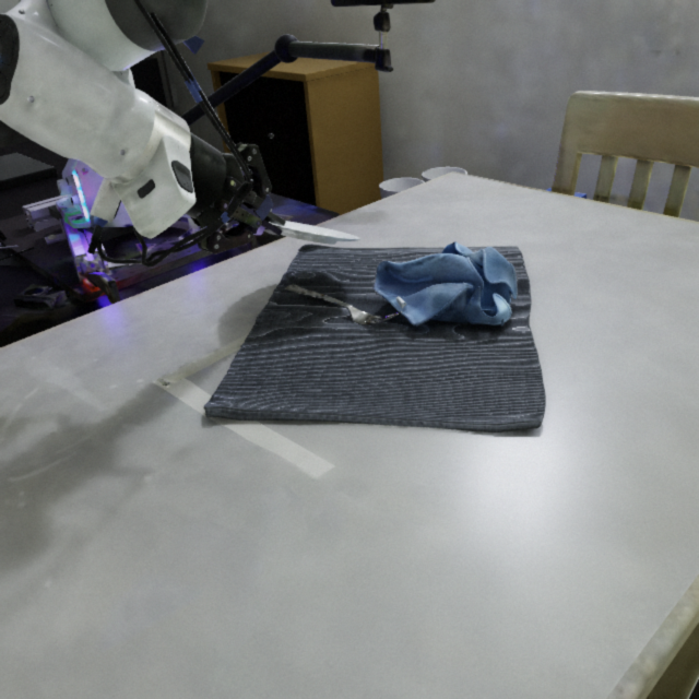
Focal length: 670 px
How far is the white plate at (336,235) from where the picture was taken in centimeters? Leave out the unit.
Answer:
89.3
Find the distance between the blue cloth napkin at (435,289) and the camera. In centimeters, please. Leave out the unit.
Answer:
76.5
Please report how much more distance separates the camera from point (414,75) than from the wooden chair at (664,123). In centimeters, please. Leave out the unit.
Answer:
125.4
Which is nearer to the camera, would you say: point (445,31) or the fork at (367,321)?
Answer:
fork at (367,321)
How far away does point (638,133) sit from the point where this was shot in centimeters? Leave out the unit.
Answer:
111.5
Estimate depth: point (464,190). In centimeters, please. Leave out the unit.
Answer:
118.4
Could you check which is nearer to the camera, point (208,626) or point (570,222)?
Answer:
point (208,626)
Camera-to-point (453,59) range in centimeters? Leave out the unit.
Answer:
219.0
